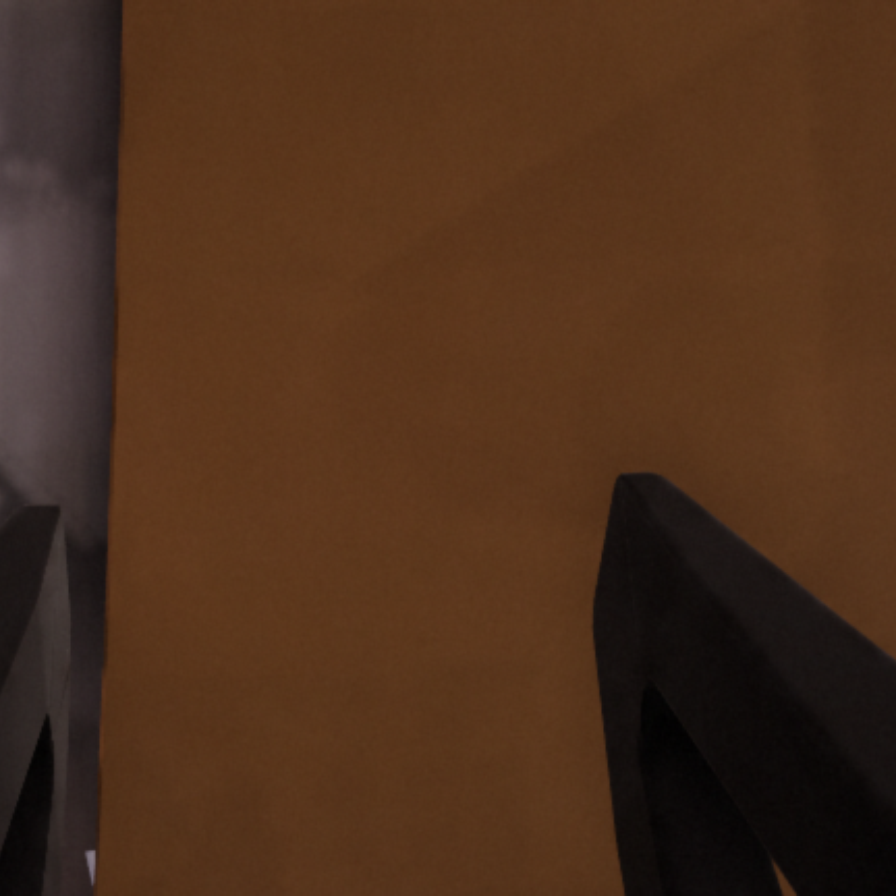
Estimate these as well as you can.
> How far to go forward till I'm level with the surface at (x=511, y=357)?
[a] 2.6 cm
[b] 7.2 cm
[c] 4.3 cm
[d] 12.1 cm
c
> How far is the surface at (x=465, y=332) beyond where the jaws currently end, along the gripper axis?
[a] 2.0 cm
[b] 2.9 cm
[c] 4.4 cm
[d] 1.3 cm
c
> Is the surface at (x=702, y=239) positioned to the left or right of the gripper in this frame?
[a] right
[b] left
a
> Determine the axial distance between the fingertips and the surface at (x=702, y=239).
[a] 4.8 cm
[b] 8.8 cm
a
